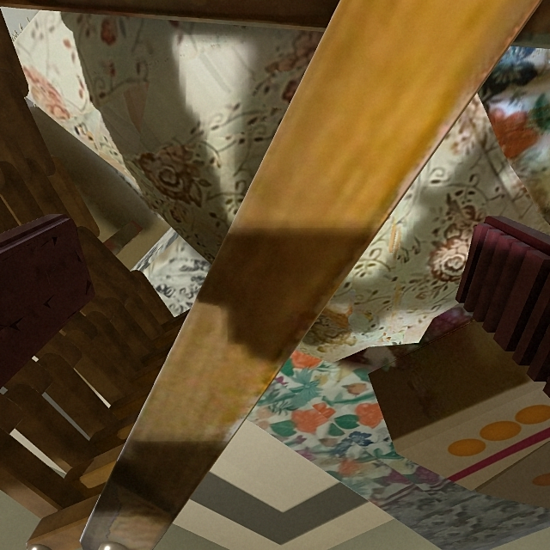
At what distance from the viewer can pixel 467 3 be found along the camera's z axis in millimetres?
64

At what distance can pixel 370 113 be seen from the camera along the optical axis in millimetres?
73

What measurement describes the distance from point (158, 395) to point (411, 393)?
72.7 cm

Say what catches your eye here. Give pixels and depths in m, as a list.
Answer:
- chair (133, 231): 1.046 m

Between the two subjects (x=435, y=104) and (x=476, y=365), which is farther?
(x=476, y=365)

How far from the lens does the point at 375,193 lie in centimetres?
8.1

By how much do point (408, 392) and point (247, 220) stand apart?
75.8cm

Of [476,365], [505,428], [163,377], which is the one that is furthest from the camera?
[476,365]

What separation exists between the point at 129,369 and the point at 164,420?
219 millimetres

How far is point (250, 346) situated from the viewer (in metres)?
0.103

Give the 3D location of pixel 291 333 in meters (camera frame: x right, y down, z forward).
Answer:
(0.005, 0.019, 0.100)

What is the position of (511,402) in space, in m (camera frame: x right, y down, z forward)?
(0.438, 0.236, 0.583)

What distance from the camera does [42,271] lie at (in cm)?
6.3

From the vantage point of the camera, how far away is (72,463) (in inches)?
9.02

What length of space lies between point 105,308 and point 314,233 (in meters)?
0.283

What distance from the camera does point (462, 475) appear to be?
2.196 ft

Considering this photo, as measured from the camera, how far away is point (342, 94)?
71 millimetres

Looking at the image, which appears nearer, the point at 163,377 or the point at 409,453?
the point at 163,377
